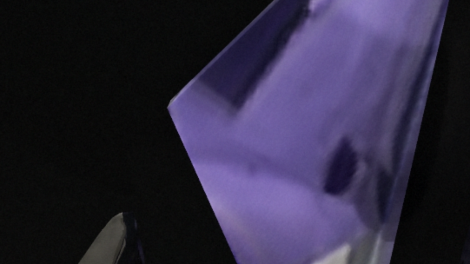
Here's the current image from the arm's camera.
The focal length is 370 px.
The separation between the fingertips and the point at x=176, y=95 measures 5 cm.
